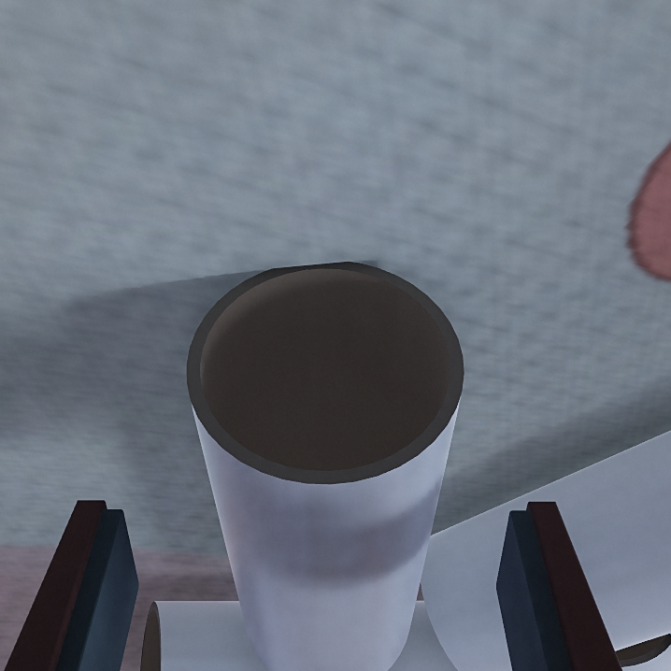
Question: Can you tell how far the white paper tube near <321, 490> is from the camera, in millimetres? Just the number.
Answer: 109

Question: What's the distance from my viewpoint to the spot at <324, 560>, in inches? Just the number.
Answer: 5

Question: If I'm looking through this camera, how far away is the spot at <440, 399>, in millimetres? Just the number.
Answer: 130

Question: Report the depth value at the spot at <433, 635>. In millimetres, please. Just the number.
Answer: 216

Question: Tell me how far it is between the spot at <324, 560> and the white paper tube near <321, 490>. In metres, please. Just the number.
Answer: 0.02

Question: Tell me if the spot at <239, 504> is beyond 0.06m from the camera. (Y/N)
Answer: Y

